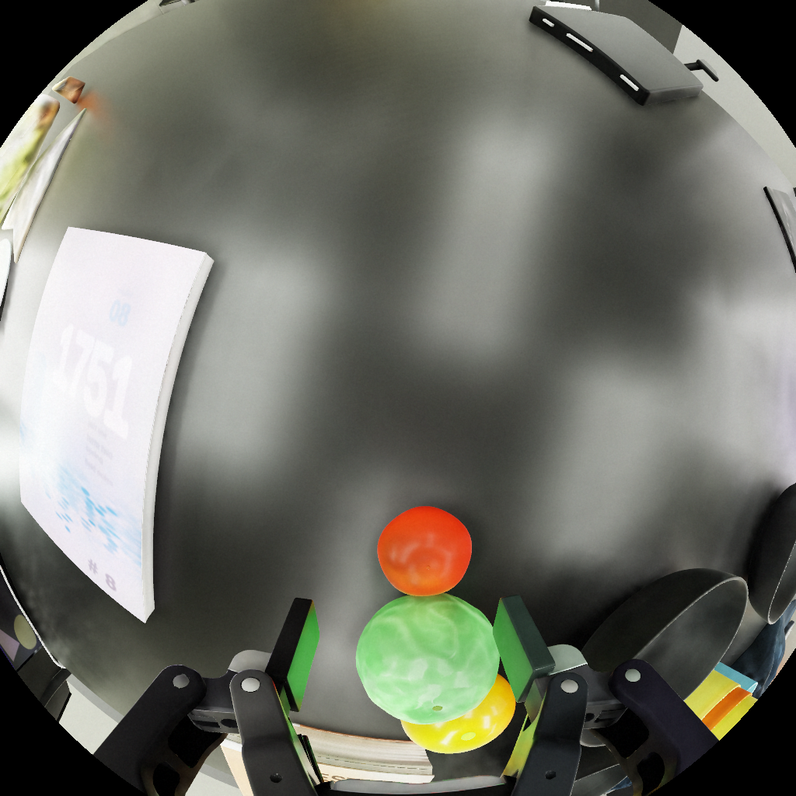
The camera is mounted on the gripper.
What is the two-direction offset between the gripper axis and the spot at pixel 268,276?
It's 8 cm to the left and 14 cm up.
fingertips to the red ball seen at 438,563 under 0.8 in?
No
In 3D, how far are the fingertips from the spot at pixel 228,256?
roughly 21 cm
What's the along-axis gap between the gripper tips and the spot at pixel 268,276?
8 cm.
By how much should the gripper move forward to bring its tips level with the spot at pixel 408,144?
Looks like 9 cm.
